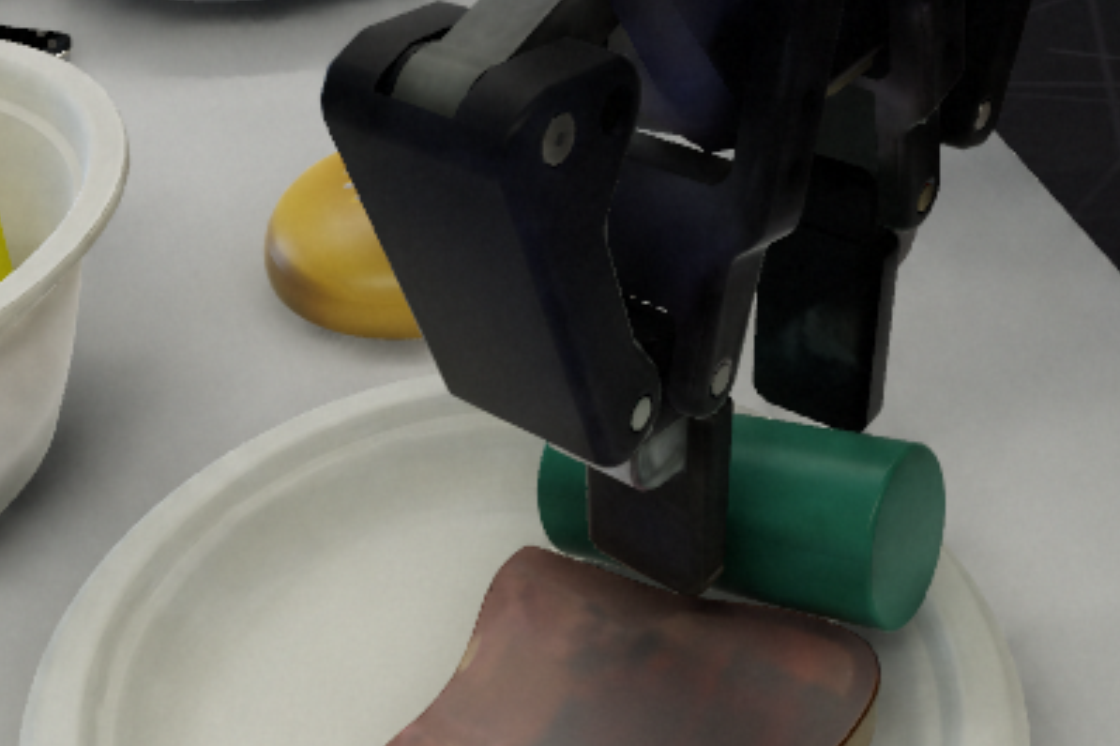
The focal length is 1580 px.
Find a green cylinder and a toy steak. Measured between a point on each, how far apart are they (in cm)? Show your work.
Green cylinder: at (831, 541), depth: about 23.3 cm
Toy steak: at (716, 741), depth: about 23.0 cm
Difference in the image plane: about 3.4 cm
Depth difference = 23.3 - 23.0 = 0.3 cm
Distance = sqrt(difference in the image plane^2 + depth difference^2) = sqrt(3.4^2 + 0.3^2) = 3.4 cm
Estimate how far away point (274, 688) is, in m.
0.26
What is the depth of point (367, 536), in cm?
28.9
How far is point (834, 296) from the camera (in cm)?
25.4
